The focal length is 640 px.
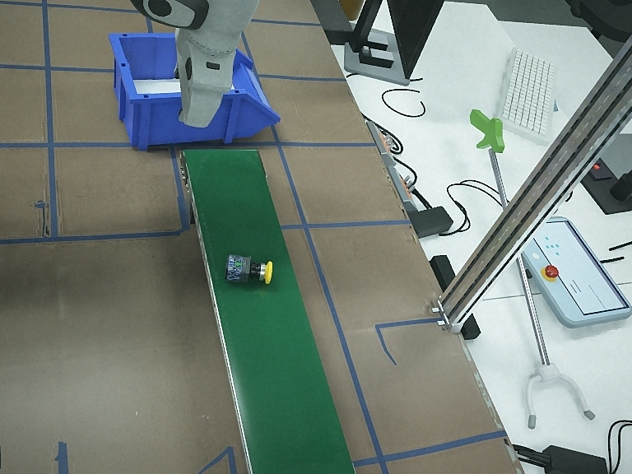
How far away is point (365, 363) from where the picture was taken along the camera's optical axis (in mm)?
1154

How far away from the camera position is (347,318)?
1.21 m

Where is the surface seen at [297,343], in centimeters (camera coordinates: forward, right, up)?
(106.2, -3.1, -17.7)

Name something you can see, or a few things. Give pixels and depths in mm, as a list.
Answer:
- green conveyor belt (271, 326): 1071 mm
- yellow-capped button (236, 267): 1086 mm

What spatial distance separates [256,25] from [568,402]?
121.3cm

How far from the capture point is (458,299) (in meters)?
1.20

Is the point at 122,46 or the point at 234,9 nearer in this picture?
the point at 234,9

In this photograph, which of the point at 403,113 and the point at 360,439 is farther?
the point at 403,113

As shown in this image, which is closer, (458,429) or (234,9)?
(234,9)

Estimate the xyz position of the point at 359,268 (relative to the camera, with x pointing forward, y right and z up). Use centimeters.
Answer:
(128.8, 8.7, -6.4)

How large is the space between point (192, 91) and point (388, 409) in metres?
0.62

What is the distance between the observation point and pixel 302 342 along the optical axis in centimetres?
106.5

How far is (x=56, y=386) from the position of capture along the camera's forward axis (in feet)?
3.24

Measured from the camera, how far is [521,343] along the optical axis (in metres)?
1.38

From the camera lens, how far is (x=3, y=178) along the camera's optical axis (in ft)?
3.96

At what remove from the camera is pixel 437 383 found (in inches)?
45.93

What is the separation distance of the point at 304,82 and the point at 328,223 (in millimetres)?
464

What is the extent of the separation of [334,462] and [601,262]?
3.210ft
